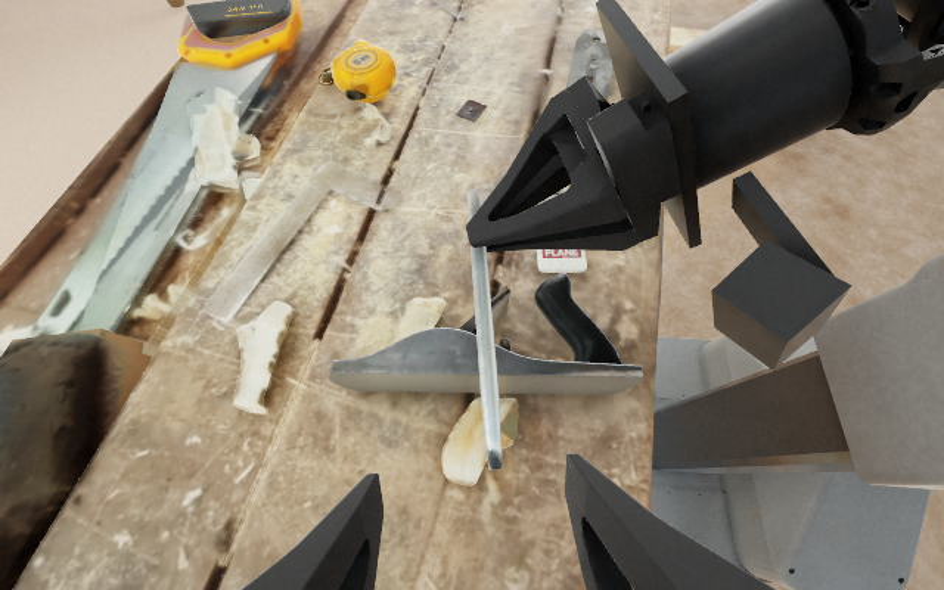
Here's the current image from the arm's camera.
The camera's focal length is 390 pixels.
**the move, not forward, that aims the claw at the thin steel rod at pixel <481, 266>? (in cm) Digits only. Count left and down as positive.**
(-0.7, -3.2)

**In the gripper frame, what is the left/right and up/down move toward the point at <21, 547>? (in cm) Digits only. Use signs: + is left and down.**
(30.2, 16.4)

**Which way, and how far, should the hand shift sideways to be centered on the yellow tape measure at pixel <376, 77>? (in cm) Digits only. Positive means left.**
9.3

**how far to strafe and how far to raise or lower to aim at the point at <245, 189>
(in cm) Digits only. Positive means left and down.**
(24.4, -5.3)

